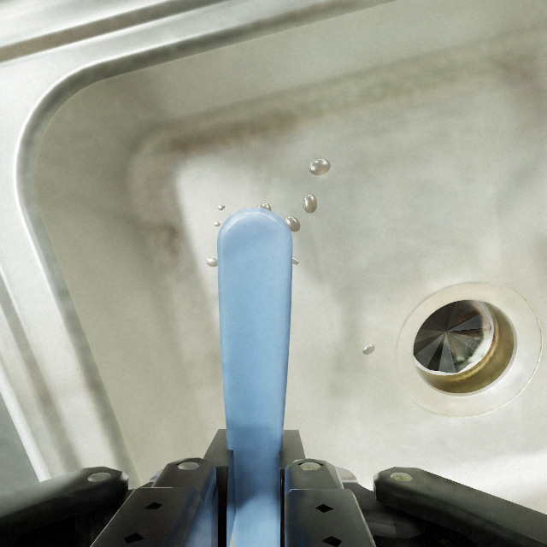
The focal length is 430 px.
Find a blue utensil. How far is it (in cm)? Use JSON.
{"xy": [252, 252], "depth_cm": 9.6}
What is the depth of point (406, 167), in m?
0.311
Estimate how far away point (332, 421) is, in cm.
36.3
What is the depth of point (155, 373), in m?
0.274
